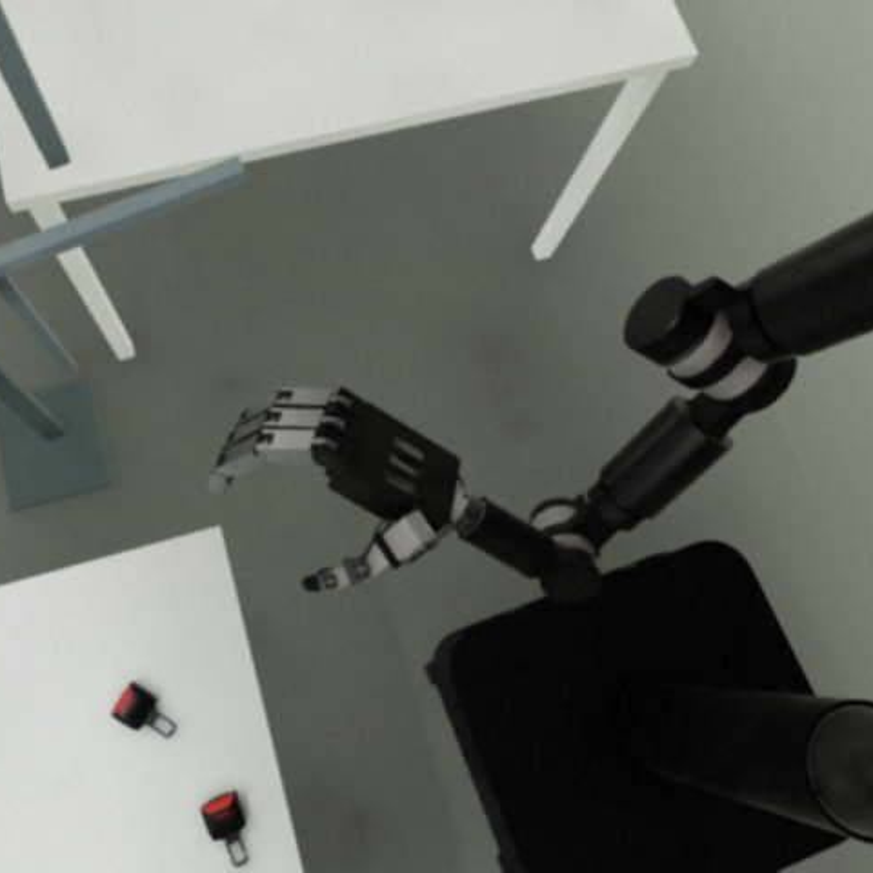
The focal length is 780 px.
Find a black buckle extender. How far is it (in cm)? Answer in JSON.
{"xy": [220, 822], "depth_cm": 101.8}
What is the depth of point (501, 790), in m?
1.382
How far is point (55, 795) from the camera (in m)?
1.048
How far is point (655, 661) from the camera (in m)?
1.452
